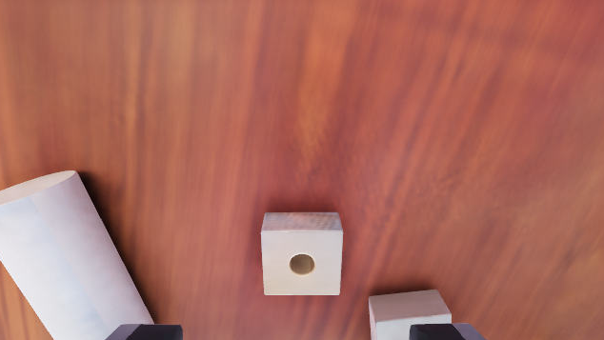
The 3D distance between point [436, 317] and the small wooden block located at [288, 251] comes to 7cm.
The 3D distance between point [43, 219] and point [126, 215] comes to 3cm.
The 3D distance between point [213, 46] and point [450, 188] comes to 10cm.
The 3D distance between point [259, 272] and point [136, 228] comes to 5cm.
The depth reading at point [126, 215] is 13cm.
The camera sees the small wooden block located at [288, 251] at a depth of 11cm.
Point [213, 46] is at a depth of 10cm.
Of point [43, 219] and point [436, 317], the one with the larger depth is point [436, 317].
